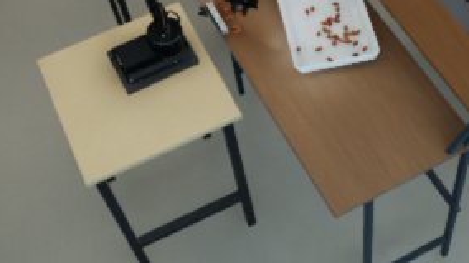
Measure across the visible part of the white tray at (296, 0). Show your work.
True size ≈ 24.4 cm
Edges: (284, 25), (363, 1)
Apparent size = sqrt((363 - 284)^2 + (25 - 1)^2) = 83 px
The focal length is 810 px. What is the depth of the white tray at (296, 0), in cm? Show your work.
Depth = focal length * true size / apparent size = 810 * 24.4 / 83 = 238.1 cm
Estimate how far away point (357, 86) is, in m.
2.249
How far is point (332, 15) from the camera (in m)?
2.394
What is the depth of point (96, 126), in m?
2.282
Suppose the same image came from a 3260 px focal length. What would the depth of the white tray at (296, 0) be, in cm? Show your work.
Depth = focal length * true size / apparent size = 3260 * 24.4 / 83 = 958.4 cm
